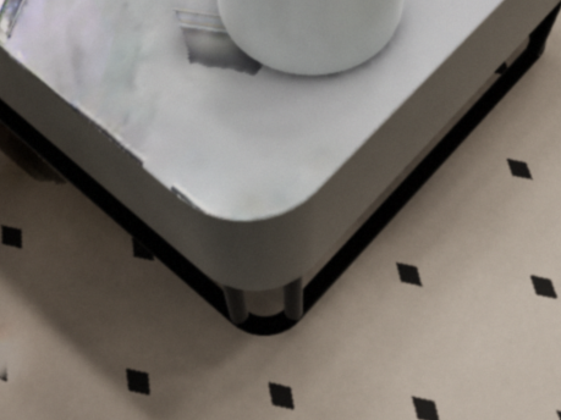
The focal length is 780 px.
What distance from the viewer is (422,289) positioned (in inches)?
34.19

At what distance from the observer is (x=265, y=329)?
2.731ft

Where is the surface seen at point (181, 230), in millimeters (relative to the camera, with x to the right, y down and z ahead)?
(-75, 15, 600)

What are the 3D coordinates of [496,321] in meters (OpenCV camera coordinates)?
(0.238, 0.123, 0.850)

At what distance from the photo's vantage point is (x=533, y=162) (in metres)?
0.936

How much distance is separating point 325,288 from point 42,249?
0.326 m

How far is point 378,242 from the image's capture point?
2.936 ft

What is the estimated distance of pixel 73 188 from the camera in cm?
93.5

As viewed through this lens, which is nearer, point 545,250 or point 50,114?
point 50,114

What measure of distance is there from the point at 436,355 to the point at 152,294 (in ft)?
1.047

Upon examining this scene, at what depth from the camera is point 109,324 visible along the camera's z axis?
86.1 centimetres

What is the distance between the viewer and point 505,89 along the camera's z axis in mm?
960

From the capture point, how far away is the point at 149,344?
84.9 centimetres

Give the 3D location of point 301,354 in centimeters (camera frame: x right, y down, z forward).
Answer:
(2.2, 15.6, 84.0)

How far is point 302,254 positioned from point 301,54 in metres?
0.159

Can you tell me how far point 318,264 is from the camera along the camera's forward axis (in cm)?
88.5

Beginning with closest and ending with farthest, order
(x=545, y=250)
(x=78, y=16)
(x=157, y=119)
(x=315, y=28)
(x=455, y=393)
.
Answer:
(x=315, y=28), (x=157, y=119), (x=78, y=16), (x=455, y=393), (x=545, y=250)

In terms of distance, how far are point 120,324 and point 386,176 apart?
364 mm

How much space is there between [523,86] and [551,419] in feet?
1.377

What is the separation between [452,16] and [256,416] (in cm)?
45.3

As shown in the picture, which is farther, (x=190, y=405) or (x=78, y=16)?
(x=190, y=405)

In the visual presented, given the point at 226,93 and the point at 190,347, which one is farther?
the point at 190,347

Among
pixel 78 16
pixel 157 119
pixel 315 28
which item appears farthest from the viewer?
pixel 78 16
